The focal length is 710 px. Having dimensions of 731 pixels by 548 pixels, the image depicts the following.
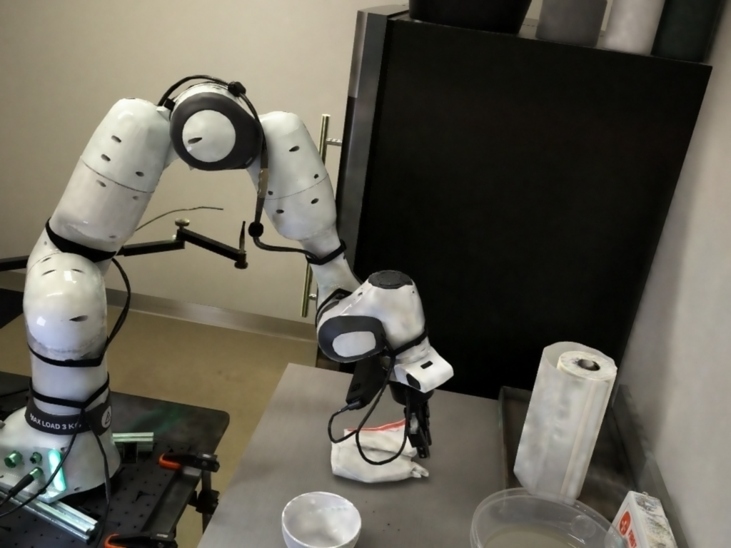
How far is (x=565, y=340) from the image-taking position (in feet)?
5.569

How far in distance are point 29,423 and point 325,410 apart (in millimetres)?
648

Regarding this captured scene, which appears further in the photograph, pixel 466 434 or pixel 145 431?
pixel 466 434

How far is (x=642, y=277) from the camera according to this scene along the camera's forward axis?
1.613 meters

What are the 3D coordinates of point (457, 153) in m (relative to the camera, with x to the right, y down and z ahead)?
(0.204, -0.268, 1.572)

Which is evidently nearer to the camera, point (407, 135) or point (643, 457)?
point (643, 457)

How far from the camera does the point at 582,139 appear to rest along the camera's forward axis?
1521mm

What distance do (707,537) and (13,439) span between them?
1.101 metres

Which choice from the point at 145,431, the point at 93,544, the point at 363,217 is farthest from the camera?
the point at 363,217

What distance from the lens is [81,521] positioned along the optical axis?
1.100m

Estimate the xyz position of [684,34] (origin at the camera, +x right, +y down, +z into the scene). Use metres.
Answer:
(0.644, -0.484, 1.430)

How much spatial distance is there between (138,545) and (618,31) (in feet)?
4.290

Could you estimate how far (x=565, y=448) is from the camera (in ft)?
4.360

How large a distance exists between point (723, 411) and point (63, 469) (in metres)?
1.045

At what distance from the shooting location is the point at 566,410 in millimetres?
1301

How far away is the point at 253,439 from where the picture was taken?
4.768 ft

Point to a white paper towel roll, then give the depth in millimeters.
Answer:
(551, 424), 1322 millimeters

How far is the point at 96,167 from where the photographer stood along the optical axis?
3.153 feet
